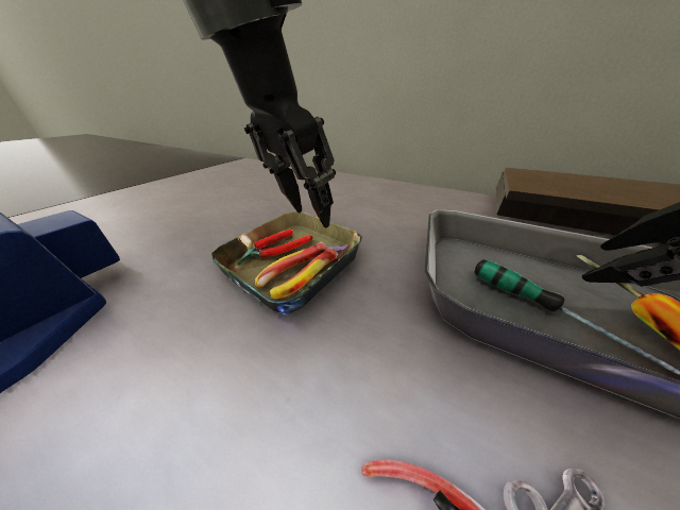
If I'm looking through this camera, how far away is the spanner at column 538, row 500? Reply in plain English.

I'd say 13.2 cm.

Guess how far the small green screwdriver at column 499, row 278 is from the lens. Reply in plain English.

Roughly 29.3 cm.

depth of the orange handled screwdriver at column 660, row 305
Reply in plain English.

Close to 23.3 cm.

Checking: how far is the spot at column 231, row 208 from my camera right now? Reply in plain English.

About 53.5 cm from the camera.

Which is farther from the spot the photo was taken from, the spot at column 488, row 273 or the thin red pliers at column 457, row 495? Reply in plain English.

The spot at column 488, row 273 lies farther out.

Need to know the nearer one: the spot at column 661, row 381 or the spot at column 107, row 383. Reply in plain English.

It's the spot at column 661, row 381.

